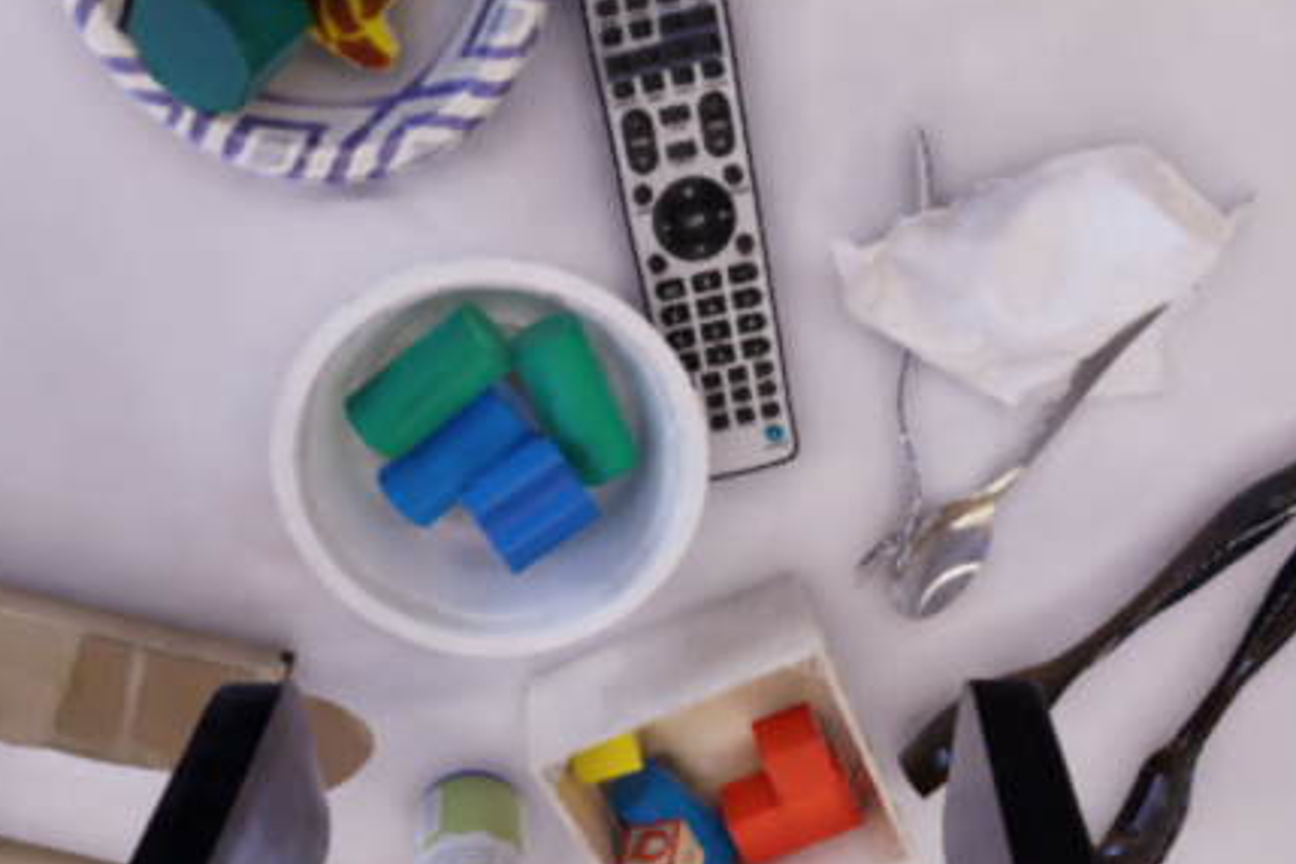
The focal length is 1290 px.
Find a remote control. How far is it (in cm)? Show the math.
Pixel: (696, 206)
Edge pixels: (619, 204), (754, 178)
Apparent size = sqrt((754 - 619)^2 + (204 - 178)^2) = 137 px
Real size ≈ 4.9 cm
Depth = focal length * real size / apparent size = 1290 * 4.9 / 137 = 46.1 cm
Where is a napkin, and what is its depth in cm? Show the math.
Pixel: (1016, 282)
Edge pixels: (843, 290), (1214, 266)
Apparent size = sqrt((1214 - 843)^2 + (290 - 266)^2) = 372 px
Real size ≈ 13.3 cm
Depth = focal length * real size / apparent size = 1290 * 13.3 / 372 = 46.1 cm
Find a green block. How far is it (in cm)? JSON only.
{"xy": [197, 1], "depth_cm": 37.9}
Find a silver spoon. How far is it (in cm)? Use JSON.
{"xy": [965, 530], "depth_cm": 57.2}
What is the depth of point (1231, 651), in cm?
63.0
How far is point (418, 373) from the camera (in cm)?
46.3
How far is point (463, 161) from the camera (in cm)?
46.8
